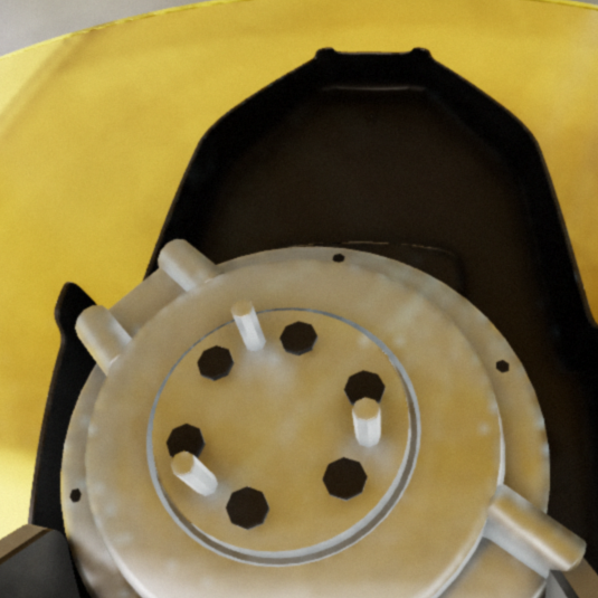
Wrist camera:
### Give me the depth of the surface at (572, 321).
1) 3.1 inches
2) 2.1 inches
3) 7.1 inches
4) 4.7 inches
4)

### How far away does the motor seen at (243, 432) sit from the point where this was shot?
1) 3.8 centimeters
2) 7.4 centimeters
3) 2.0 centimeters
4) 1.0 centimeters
2)

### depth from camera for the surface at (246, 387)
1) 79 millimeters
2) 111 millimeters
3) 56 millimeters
1)

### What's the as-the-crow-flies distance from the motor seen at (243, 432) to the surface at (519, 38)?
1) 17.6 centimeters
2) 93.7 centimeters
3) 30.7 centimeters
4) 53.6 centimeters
3)

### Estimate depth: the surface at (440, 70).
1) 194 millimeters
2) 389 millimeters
1)

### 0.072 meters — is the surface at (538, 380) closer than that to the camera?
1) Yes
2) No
2)

